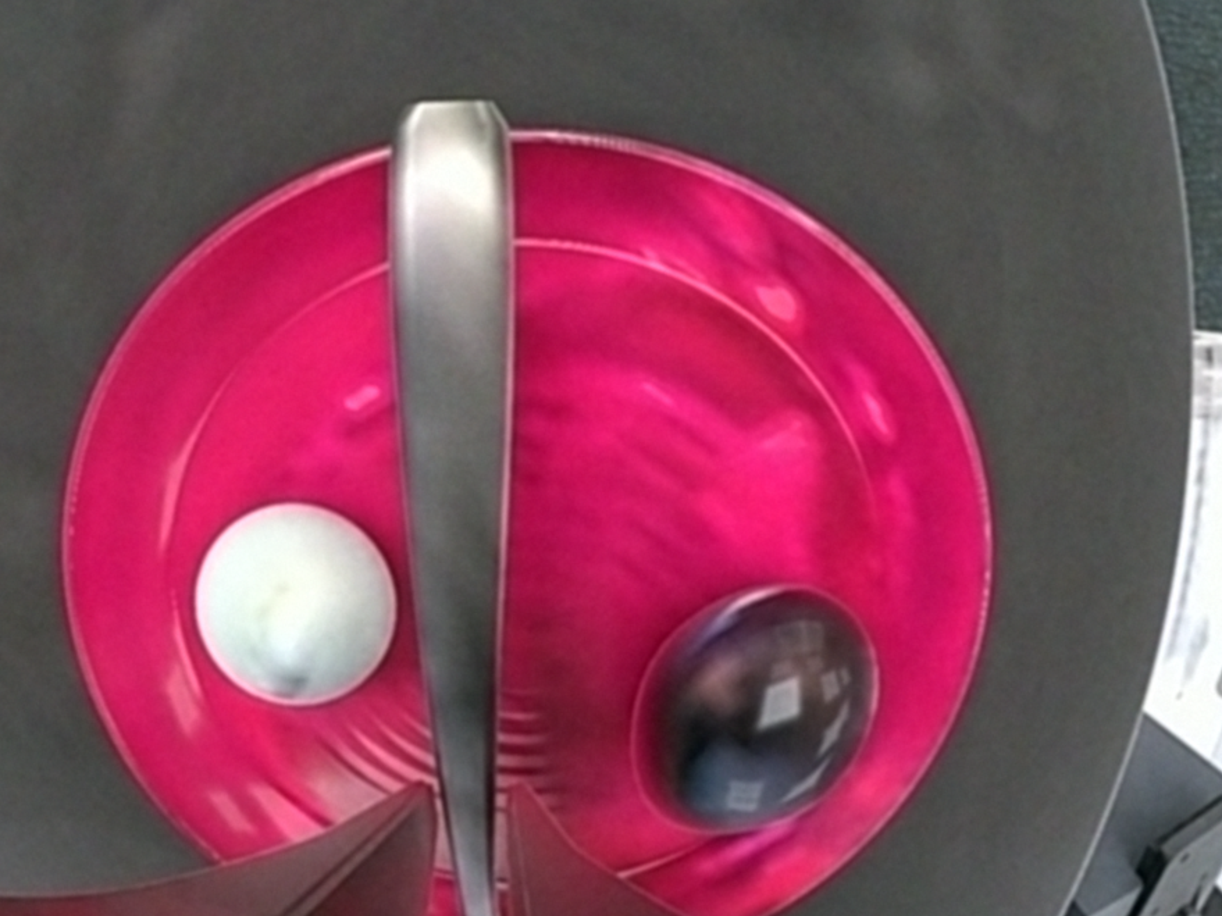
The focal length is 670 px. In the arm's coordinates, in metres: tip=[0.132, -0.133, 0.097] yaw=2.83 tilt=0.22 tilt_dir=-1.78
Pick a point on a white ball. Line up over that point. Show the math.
White ball: at (334, 598)
Going straight down, the gripper lands at: (486, 668)
Error right in the picture ≈ -0.021 m
Error up in the picture ≈ 0.029 m
Picture right, in the arm's axes = (cos(yaw), sin(yaw)) = (cos(2.83), sin(2.83)) = (-0.952, 0.307)
Picture up, in the arm's axes = (-sin(yaw), cos(yaw)) = (-0.307, -0.952)
Move = error right × picture right + error up × picture up = -0.021 × (-0.952, 0.307) + 0.029 × (-0.307, -0.952) = (0.011, -0.034) m
New position = tip + move = (0.132, -0.133) + (0.011, -0.034) = (0.143, -0.167) m
Length of the move = √(0.011² + (-0.034)²) = 0.036 m
Lined up already (within 0.02 m)? 0.036 ≥ 0.02, so no
